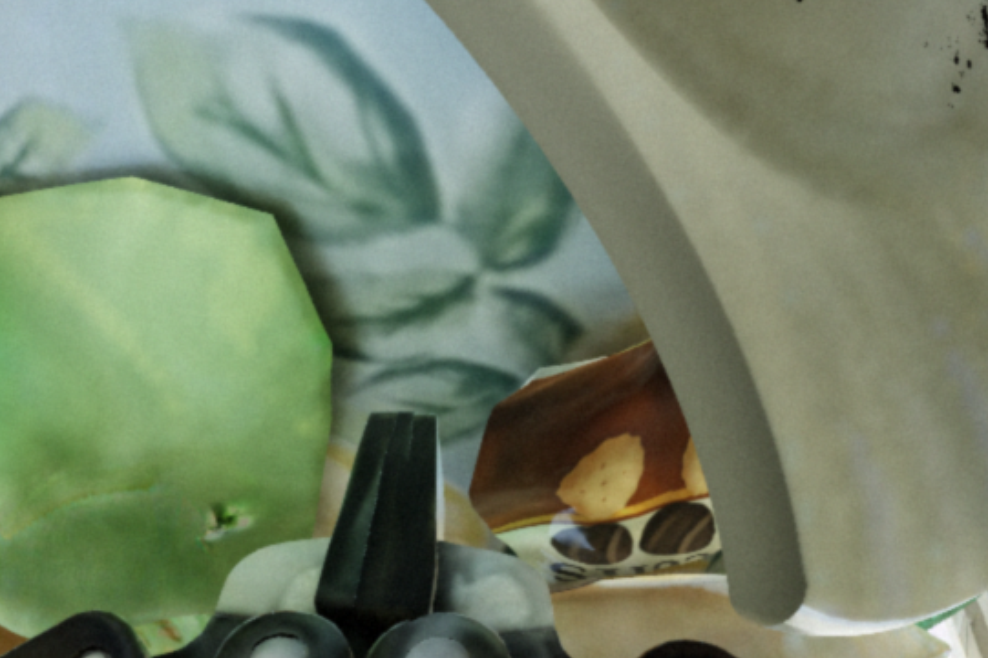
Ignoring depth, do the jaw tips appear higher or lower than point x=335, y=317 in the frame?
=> Lower.
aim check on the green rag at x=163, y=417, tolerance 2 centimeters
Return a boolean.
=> False
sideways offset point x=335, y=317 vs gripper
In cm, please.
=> Left by 1.5 centimeters.
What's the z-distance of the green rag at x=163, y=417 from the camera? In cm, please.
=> 8.6 centimeters.
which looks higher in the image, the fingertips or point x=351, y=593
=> The fingertips.
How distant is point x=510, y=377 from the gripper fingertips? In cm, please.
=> 2.6 centimeters.
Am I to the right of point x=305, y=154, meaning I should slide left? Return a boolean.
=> True
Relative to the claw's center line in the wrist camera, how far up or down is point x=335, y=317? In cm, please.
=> Up by 1.8 centimeters.
